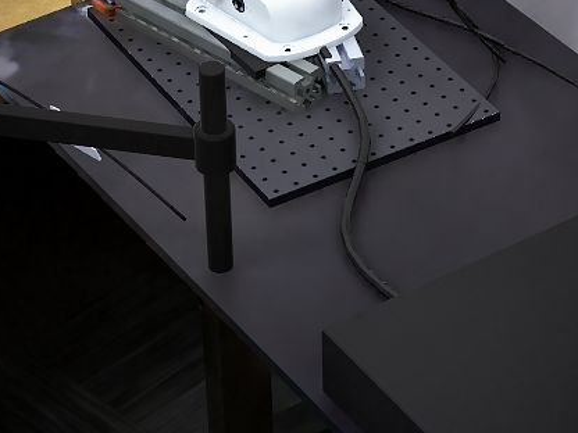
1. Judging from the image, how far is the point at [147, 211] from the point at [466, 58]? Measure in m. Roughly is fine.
Approx. 0.5 metres.
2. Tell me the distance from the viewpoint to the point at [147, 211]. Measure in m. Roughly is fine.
Approx. 2.8 metres.
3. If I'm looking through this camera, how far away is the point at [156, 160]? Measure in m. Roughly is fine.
Approx. 2.8 metres.
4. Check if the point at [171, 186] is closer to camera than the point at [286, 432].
Yes.
